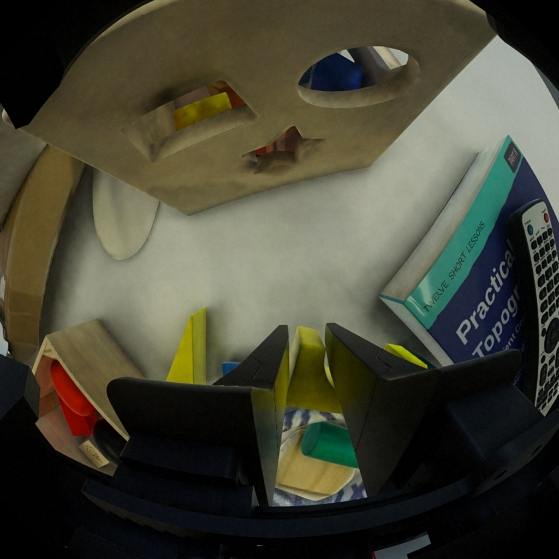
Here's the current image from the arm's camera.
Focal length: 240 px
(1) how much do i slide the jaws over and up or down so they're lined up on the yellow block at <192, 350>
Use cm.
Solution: Go 6.4cm left and 2.6cm down.
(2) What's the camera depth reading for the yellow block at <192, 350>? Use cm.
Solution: Around 13.7cm.
